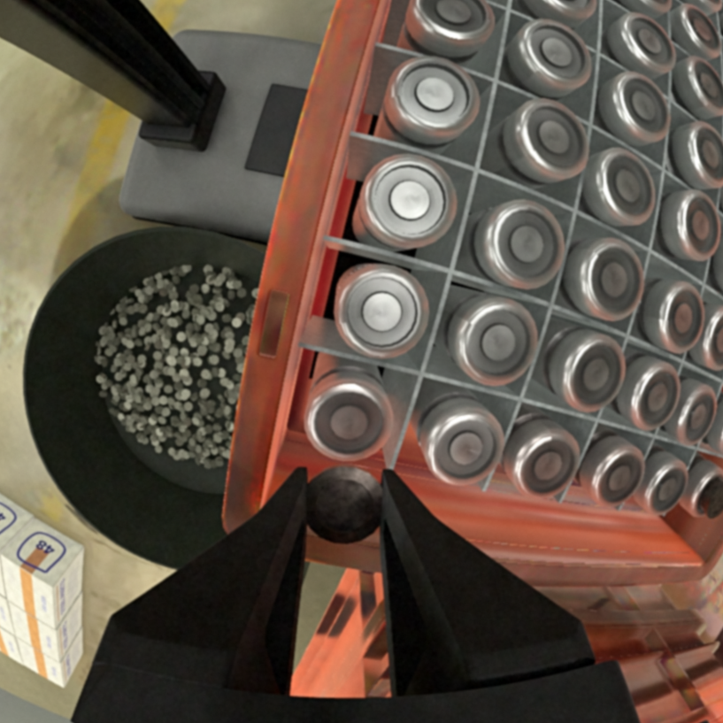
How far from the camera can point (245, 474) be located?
0.466 ft

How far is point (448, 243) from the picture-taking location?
154 mm

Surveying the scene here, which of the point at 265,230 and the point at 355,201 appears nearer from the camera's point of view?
the point at 355,201

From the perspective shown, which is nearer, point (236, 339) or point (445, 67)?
point (445, 67)

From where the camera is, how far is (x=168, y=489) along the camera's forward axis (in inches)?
42.19

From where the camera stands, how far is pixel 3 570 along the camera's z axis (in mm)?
906

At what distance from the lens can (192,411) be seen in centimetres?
105.0

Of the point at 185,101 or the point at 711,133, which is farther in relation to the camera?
the point at 185,101

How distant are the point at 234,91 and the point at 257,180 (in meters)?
0.216

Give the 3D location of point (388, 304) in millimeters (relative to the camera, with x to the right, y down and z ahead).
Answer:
(9, -19, 139)

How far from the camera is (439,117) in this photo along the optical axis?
124 mm

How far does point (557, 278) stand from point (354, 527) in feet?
0.392

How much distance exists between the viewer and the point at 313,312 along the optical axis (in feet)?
0.738

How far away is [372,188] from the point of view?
0.413 feet

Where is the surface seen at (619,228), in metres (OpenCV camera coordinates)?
(0.128, -0.067, 0.168)

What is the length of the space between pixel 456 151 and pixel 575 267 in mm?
77

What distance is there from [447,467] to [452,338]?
5.1 centimetres
